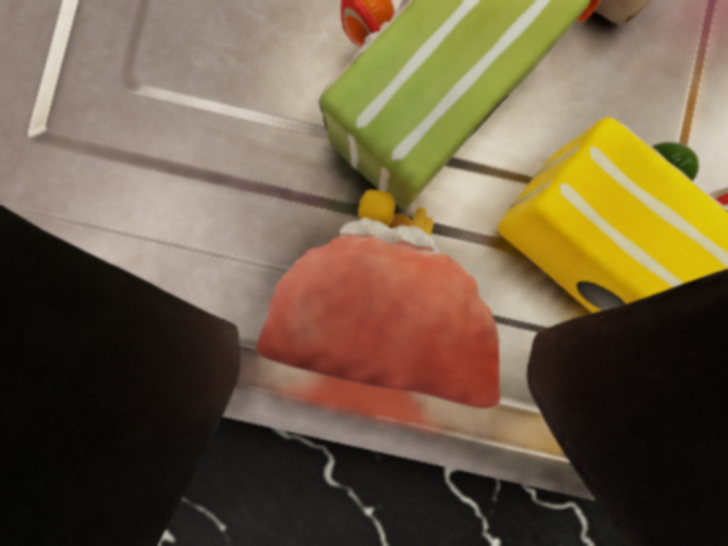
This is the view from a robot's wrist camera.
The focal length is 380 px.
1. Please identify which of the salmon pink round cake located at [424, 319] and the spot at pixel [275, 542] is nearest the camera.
the salmon pink round cake located at [424, 319]
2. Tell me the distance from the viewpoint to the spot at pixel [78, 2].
Roughly 12.0 cm.
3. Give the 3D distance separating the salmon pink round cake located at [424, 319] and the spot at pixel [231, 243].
About 7.1 cm.
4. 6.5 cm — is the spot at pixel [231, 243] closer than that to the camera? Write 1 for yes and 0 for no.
0
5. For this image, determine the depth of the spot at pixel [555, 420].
Somewhere near 7.9 cm.
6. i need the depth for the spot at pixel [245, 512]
Maybe 11.7 cm.
